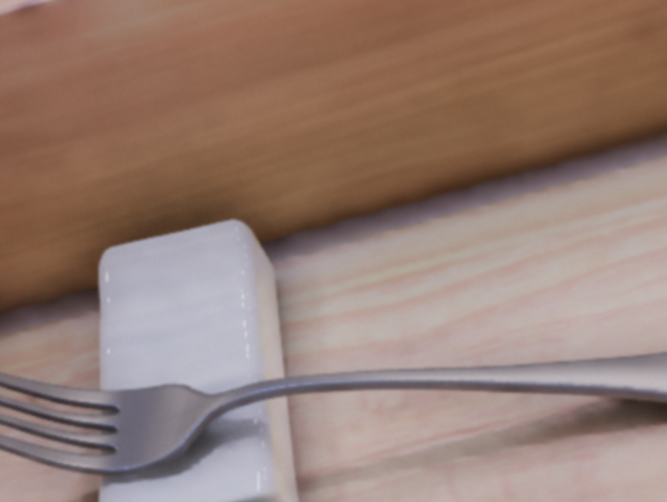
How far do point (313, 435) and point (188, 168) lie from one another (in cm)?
8.8

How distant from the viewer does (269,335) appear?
0.475 metres

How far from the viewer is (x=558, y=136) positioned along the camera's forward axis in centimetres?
51.3

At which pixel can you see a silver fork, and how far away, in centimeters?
[163, 410], 44.3 centimeters

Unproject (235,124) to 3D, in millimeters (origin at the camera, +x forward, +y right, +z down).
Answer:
(501, -25, -33)

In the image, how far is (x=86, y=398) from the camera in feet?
1.472

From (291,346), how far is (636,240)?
0.090 meters

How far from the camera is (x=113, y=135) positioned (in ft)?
1.638

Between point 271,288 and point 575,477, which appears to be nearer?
point 575,477

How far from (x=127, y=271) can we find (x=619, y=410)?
13.2cm

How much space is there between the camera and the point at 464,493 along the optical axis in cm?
43.1

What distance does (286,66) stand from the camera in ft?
1.614

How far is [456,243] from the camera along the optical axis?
1.647ft

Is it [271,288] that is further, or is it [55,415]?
[271,288]

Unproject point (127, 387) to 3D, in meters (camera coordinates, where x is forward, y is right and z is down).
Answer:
(0.458, -0.049, 0.032)

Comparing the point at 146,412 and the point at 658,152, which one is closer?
the point at 146,412

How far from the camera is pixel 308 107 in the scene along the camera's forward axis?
1.640 ft
